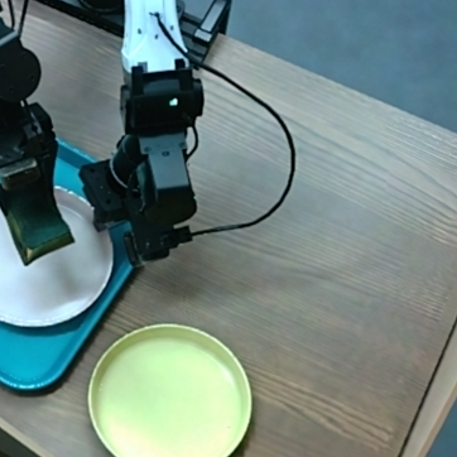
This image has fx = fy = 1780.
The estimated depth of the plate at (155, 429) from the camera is 2.01 m.
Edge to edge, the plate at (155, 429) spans 0.18 m.
